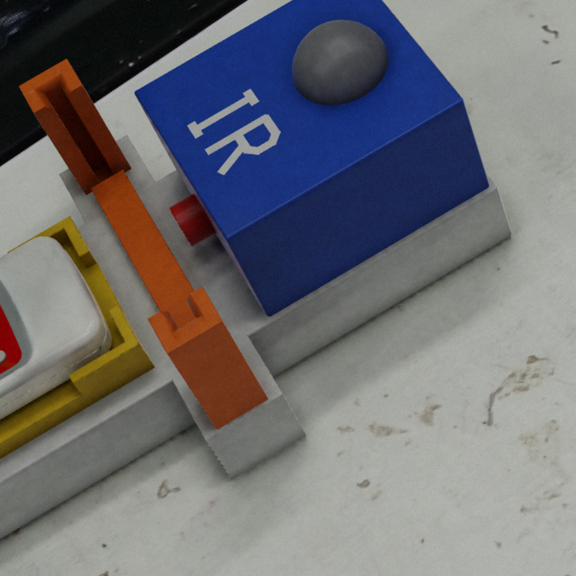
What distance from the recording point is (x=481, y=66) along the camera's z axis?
650mm

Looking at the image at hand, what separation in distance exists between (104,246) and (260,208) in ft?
0.310

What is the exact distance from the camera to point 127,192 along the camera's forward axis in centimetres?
61.7

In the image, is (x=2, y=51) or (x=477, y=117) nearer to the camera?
(x=477, y=117)

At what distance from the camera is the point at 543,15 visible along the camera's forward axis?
2.150ft

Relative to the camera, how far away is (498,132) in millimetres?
630

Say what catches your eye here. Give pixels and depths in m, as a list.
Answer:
- blue box (272,114): 0.560 m

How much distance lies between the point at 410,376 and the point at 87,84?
8.39 inches

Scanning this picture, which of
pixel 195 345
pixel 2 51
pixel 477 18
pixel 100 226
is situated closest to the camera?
pixel 195 345

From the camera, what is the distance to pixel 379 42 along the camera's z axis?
557 millimetres

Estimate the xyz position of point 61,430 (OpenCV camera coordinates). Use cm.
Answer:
(-7.7, 4.9, 57.3)

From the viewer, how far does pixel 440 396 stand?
1.883ft

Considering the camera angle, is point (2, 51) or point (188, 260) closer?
point (188, 260)

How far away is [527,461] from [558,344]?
0.149ft

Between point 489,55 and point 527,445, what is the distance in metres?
0.173

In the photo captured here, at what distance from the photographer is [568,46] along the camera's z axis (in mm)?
643

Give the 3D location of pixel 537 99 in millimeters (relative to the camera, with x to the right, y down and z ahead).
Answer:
(95, -72, 633)

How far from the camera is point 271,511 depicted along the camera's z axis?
568 millimetres
